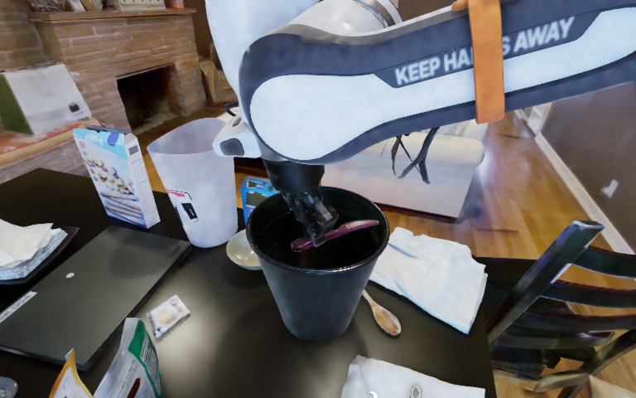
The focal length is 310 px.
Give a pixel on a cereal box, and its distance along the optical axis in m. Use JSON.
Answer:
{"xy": [119, 192], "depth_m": 0.973}

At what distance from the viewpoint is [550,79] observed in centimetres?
16.0

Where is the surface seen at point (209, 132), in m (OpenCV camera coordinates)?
(-0.331, -0.203, 0.954)

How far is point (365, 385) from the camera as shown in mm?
583

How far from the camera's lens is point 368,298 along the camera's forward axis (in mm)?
781

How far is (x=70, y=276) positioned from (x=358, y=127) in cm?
93.1

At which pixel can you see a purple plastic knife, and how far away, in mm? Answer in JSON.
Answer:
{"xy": [338, 231], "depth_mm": 522}

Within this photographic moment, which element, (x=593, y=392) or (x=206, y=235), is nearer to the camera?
(x=593, y=392)

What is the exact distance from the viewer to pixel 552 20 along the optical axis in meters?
0.142

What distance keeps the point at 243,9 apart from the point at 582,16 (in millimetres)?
226

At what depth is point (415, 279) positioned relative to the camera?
2.647 feet

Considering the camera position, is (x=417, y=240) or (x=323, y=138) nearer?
(x=323, y=138)

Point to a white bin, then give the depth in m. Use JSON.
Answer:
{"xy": [184, 158], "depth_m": 0.738}

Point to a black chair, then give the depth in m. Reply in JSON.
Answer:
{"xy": [527, 291], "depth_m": 0.724}

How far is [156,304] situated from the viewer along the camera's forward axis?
76.7 centimetres

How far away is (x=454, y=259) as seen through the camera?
0.863 meters

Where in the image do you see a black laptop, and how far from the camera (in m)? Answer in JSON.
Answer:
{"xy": [50, 322], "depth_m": 0.695}

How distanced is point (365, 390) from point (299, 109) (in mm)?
568

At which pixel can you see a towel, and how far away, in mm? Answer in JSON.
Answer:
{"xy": [427, 261], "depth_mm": 851}

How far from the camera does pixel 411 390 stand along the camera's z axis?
586mm

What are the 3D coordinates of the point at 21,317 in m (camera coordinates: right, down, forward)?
(-0.666, 0.266, 0.703)

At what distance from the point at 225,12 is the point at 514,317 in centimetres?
90.8

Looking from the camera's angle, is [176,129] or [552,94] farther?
[176,129]
